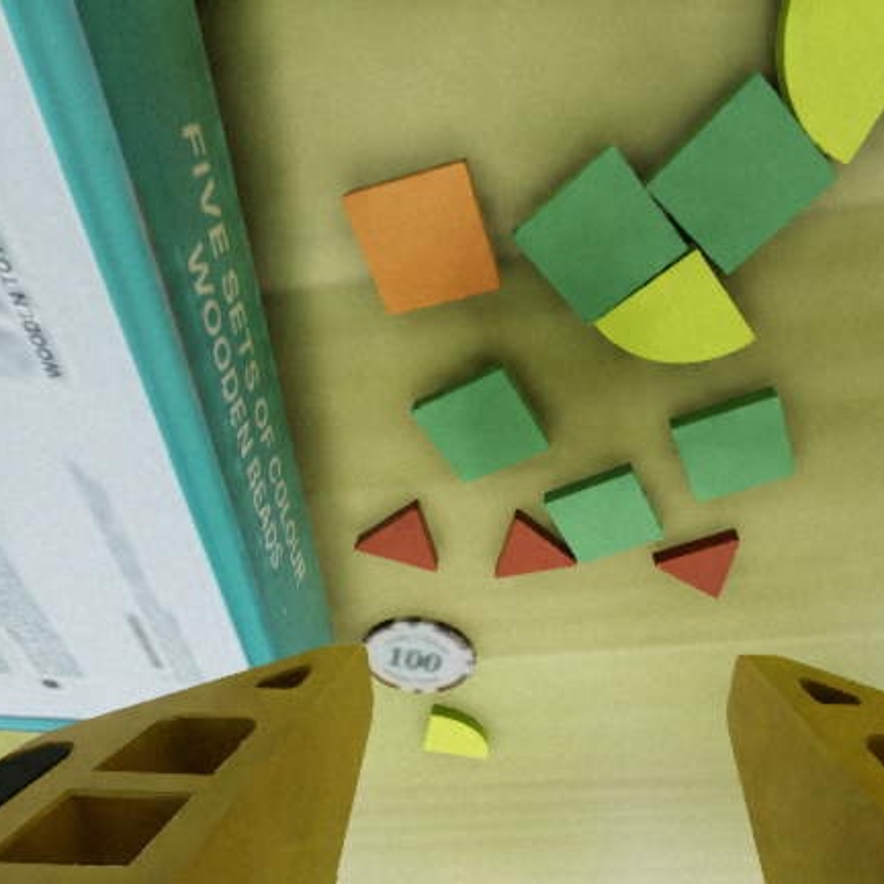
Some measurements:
Estimate the sideways and vertical offset of the green square tile near (754, 191) from the gripper's line of sight.
A: 3.9cm to the right; 6.1cm up
B: 3.9cm to the left; 6.1cm down
C: 3.9cm to the left; 6.1cm up
D: 3.9cm to the right; 6.1cm down
Answer:
A
In the gripper's own frame, what is the left/right and up/down move toward the spot at (567, 201)?
A: 0.4cm to the right; 5.9cm up
B: 0.4cm to the right; 5.9cm down
Answer:
A
I'm trying to aim at the teal game box near (172, 80) — tell me the sideways and up/down shift.
A: 6.0cm to the left; 7.8cm down
B: 6.0cm to the right; 7.8cm up
C: 6.0cm to the left; 7.8cm up
D: 6.0cm to the right; 7.8cm down
Answer:
C
How far am I from the orange square tile near (447, 228), measured at the fingertips?
A: 12.9cm
B: 8.5cm
Answer:
B
